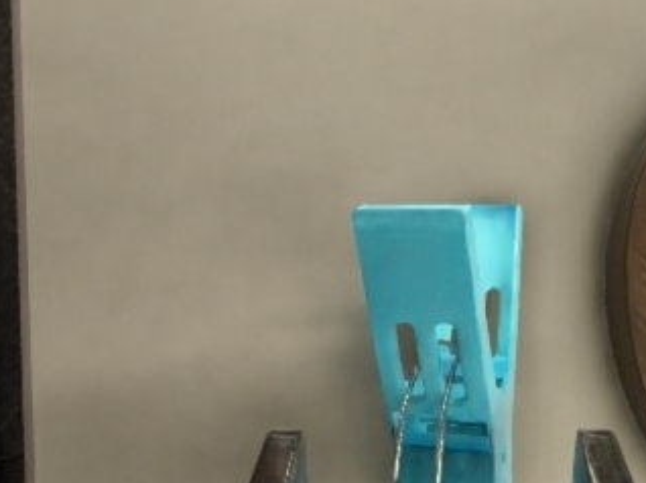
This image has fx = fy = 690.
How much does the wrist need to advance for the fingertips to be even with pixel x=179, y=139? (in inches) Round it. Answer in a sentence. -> Only counting the approach direction, pixel x=179, y=139 is forward of the fingertip plane by 3 inches.
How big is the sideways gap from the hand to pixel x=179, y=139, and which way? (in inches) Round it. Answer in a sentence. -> The TCP must translate sideways to align with pixel x=179, y=139, by 3 inches left.
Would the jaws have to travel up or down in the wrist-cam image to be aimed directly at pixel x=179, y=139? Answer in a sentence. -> To line up on pixel x=179, y=139, the camera view shows the gripper should go up.
